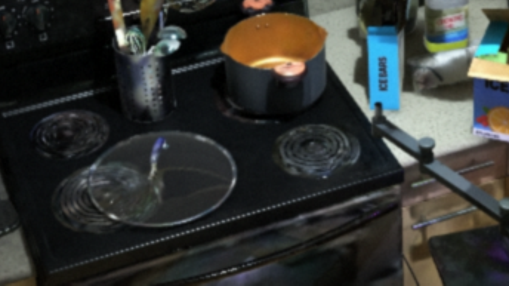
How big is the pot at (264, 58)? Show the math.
True span: about 25.0 cm
Edges: (225, 37), (325, 85)
Span in pixels = sqrt((325 - 225)^2 + (85 - 37)^2) = 111 px
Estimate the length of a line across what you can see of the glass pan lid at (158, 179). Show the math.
True span: about 30.8 cm
Edges: (87, 179), (236, 179)
Span in pixels = 236 - 87 = 149 px
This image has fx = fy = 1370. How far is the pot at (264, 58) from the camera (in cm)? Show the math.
Distance = focal length * true span / span in pixels = 1370 * 25.0 / 111 = 308.6 cm
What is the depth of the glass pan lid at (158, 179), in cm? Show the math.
Distance = focal length * true span / span in pixels = 1370 * 30.8 / 149 = 283.2 cm
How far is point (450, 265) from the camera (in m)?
2.810
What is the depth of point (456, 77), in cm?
317.7
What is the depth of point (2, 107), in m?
3.071
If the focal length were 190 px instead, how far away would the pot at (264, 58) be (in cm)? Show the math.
Distance = focal length * true span / span in pixels = 190 * 25.0 / 111 = 42.8 cm
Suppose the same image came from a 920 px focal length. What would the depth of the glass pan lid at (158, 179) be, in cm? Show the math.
Distance = focal length * true span / span in pixels = 920 * 30.8 / 149 = 190.2 cm
